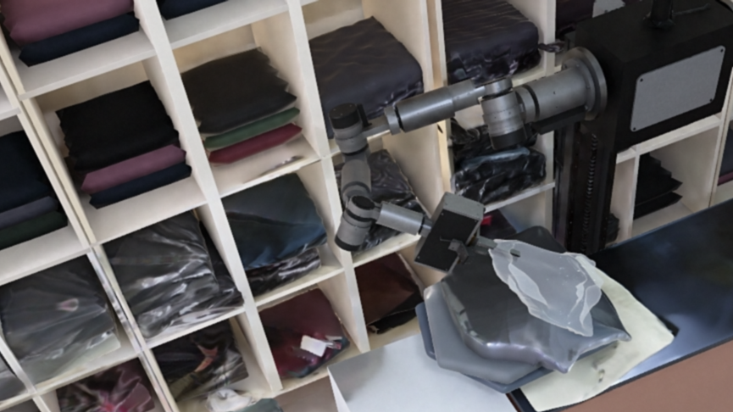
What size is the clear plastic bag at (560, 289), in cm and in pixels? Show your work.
Physical size ≈ 19.0 cm
Edge pixels: (498, 276), (599, 298)
Apparent size = √((599 − 498)² + (298 − 276)²) = 103 px
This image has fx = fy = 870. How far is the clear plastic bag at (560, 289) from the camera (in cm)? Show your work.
Distance from the camera = focal length × physical size ÷ apparent size = 870 × 19.0 ÷ 103 = 160.5 cm
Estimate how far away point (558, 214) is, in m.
2.538
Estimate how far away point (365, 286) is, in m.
2.896
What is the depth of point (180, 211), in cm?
217.4
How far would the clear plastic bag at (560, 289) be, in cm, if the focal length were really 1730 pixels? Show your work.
Distance from the camera = focal length × physical size ÷ apparent size = 1730 × 19.0 ÷ 103 = 319.1 cm
